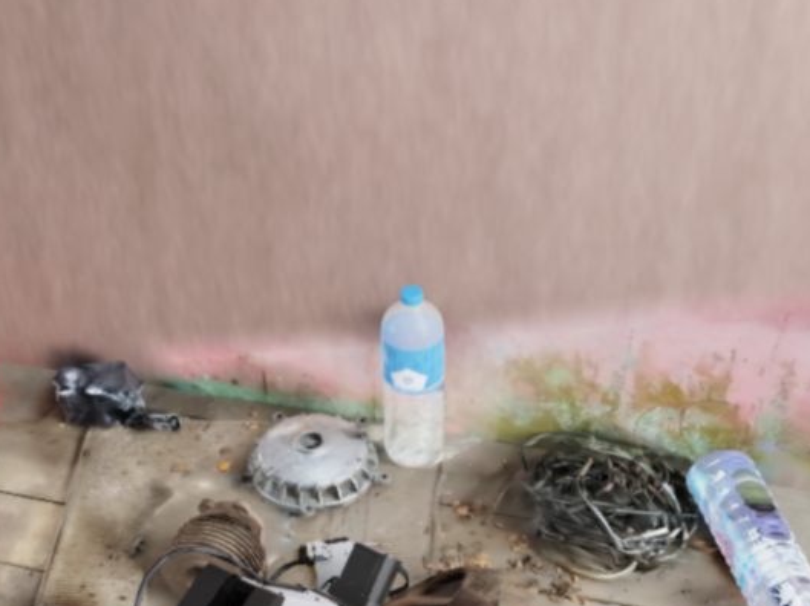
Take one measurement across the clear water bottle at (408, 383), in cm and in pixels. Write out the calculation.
Real size ≈ 8.7 cm
Endpoints: (382, 383), (443, 383)
Apparent size = 443 − 382 = 61 px
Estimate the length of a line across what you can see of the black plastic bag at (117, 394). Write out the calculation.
Real size ≈ 10.2 cm
Endpoints: (116, 425), (119, 361)
Apparent size = √((119 − 116)² + (425 − 361)²) = 64 px
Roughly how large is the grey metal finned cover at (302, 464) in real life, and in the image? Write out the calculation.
Real size ≈ 19.0 cm
Endpoints: (248, 464), (376, 464)
Apparent size = 376 − 248 = 128 px
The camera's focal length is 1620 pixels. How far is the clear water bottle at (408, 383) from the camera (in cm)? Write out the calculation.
Distance = focal length × real size / apparent size = 1620 × 8.7 / 61 = 231.0 cm
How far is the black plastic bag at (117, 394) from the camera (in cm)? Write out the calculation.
Distance = focal length × real size / apparent size = 1620 × 10.2 / 64 = 258.2 cm
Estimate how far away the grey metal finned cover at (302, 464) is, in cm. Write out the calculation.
Distance = focal length × real size / apparent size = 1620 × 19.0 / 128 = 240.5 cm
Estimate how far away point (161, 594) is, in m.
2.260
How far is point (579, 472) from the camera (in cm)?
236.2
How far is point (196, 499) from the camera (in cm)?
239.7
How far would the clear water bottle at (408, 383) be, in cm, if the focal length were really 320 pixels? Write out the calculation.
Distance = focal length × real size / apparent size = 320 × 8.7 / 61 = 45.6 cm
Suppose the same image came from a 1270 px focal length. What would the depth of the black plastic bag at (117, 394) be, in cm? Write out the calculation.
Distance = focal length × real size / apparent size = 1270 × 10.2 / 64 = 202.4 cm
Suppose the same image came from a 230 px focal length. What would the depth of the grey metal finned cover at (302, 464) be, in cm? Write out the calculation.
Distance = focal length × real size / apparent size = 230 × 19.0 / 128 = 34.1 cm
